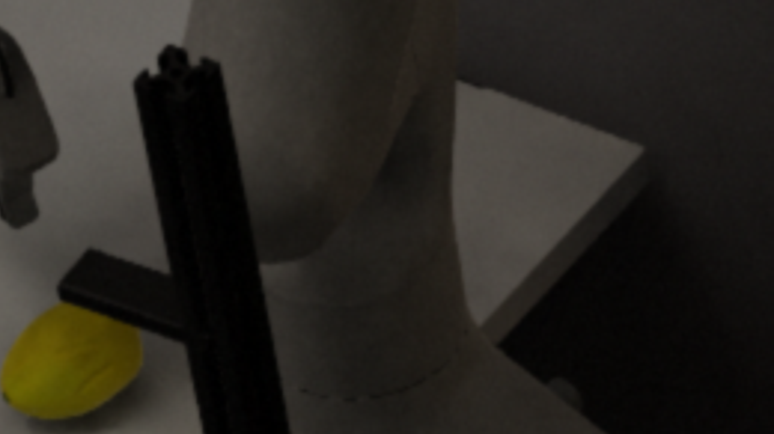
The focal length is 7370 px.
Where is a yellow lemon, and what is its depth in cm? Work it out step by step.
Pixel: (69, 343)
Edge pixels: (12, 347), (127, 385)
Apparent span = sqrt((127 - 12)^2 + (385 - 347)^2) = 121 px
True span ≈ 6.8 cm
Distance = focal length * true span / apparent span = 7370 * 6.8 / 121 = 414.2 cm
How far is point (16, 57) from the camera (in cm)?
389.1
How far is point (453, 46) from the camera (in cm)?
374.0
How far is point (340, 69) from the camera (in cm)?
360.9
